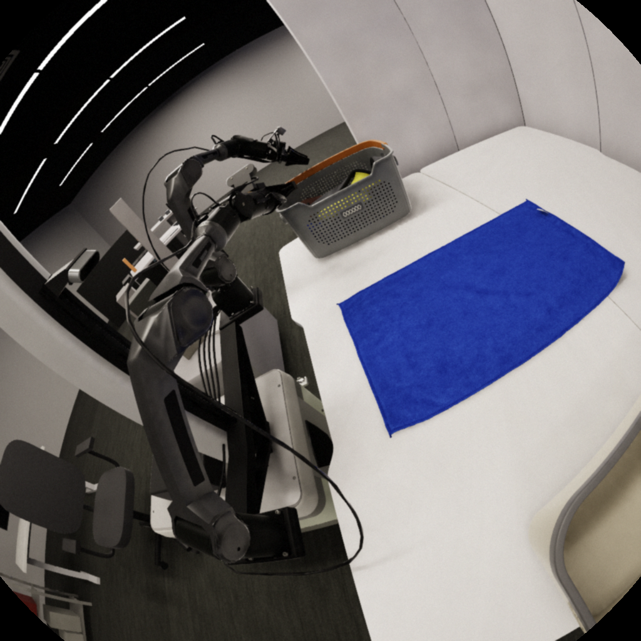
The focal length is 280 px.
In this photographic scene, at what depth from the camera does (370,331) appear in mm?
561

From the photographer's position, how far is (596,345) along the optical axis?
0.982 ft

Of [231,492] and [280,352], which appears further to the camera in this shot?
[280,352]

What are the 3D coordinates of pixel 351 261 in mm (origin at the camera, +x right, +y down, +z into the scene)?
(83, -156, 741)

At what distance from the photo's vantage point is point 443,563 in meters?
0.250

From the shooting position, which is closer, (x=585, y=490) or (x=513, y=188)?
(x=585, y=490)

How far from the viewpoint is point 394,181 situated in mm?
666

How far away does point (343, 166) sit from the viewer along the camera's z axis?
2.775 feet

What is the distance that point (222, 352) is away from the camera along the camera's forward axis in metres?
0.757

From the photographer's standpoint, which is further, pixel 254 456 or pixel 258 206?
pixel 254 456

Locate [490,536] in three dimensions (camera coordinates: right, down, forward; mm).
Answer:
(221, 281, 243)

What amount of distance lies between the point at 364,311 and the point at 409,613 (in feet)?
1.857

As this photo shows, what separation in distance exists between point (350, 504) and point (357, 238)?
0.675 metres

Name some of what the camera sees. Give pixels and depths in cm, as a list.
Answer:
- blue towel (406,347): 49.6 cm
- grey perforated basket (380,171): 64.1 cm

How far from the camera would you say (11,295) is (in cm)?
25.2

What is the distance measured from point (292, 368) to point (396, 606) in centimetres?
146.2

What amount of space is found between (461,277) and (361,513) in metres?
0.472

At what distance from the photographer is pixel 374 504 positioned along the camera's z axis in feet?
1.159
